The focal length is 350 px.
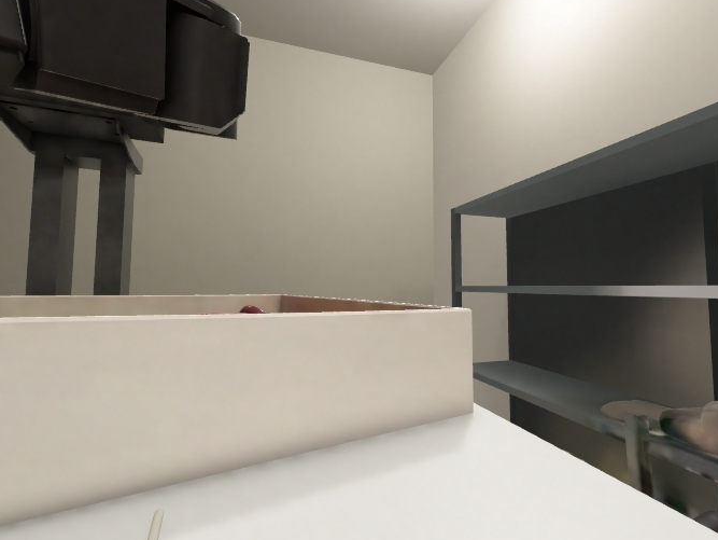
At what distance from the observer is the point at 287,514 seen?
86 mm

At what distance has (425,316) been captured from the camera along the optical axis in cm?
14.1

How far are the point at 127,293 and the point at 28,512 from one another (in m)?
0.758

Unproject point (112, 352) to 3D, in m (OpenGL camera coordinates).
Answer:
(-0.063, -0.021, -0.095)

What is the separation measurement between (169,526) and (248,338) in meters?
0.046

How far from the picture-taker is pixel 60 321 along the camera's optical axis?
0.090m

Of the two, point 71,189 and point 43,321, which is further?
point 71,189

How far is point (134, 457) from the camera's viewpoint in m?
0.096

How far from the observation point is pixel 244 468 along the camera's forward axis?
4.25 inches

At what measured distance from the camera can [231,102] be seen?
0.338m

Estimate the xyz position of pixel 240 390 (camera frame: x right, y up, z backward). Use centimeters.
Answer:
(-3.5, -3.6, -10.9)

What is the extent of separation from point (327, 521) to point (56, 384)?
0.237 ft

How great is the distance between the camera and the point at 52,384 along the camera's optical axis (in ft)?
0.293

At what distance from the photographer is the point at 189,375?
10.3 centimetres

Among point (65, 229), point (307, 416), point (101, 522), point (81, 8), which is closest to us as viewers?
point (101, 522)

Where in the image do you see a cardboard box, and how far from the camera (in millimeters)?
(135, 411), 96 millimeters

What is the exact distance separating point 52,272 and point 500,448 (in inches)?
31.28
